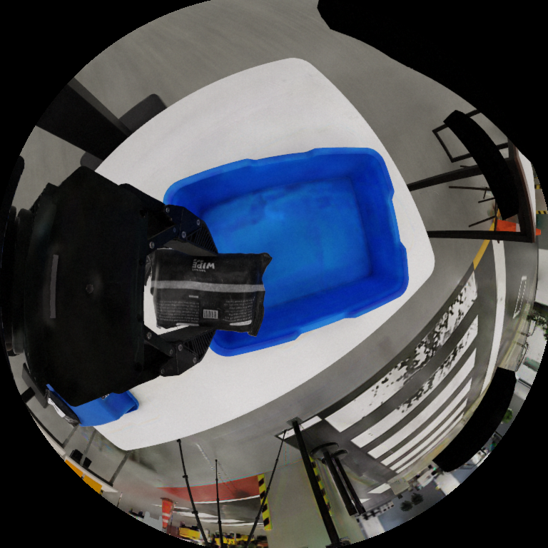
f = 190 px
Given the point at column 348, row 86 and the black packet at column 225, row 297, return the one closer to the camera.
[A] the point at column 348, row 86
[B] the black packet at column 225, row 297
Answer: [B] the black packet at column 225, row 297
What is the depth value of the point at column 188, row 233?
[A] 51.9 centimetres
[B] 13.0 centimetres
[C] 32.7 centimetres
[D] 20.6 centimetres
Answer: [B] 13.0 centimetres
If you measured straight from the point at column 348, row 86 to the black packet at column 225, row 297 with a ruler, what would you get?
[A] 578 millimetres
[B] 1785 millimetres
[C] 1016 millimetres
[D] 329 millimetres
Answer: [B] 1785 millimetres
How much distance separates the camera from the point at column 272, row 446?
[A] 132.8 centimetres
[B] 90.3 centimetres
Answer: [A] 132.8 centimetres
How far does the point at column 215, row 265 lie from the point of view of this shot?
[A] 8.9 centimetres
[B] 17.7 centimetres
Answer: [B] 17.7 centimetres
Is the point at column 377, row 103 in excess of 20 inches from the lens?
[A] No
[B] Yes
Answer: [B] Yes
